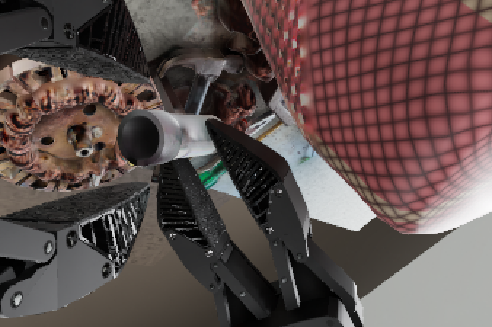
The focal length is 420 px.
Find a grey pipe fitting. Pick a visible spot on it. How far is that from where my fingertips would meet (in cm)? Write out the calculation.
Where the fingertips would meet: at (142, 133), depth ≈ 19.9 cm
Grey pipe fitting: at (178, 138), depth ≈ 21.2 cm
Ahead = object depth - fingertip depth = 21.2 - 19.9 = 1.3 cm
Right of the fingertips ≈ 1.3 cm
Down from the fingertips ≈ 0.2 cm
Distance = sqrt(ahead^2 + right^2 + down^2) = sqrt(1.3^2 + 1.3^2 + 0.2^2) = 1.8 cm
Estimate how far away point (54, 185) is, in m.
0.351
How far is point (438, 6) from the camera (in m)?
0.185
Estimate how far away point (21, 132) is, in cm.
29.1
